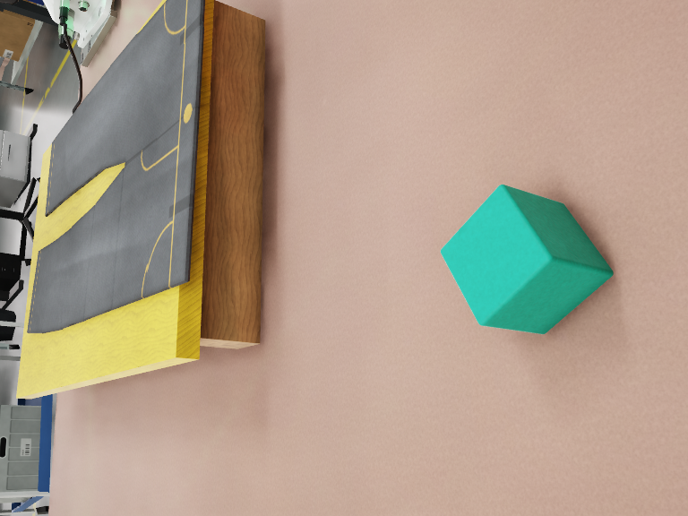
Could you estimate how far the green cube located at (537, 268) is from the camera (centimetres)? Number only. 30.8
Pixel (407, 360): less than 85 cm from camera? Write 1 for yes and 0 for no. 1
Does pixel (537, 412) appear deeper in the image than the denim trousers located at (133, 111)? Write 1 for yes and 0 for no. 0
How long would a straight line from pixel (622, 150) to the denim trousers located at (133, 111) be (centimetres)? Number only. 49.1
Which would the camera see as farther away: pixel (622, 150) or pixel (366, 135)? pixel (366, 135)
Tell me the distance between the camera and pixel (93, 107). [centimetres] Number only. 79.9
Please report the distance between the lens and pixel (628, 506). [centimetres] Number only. 31.2
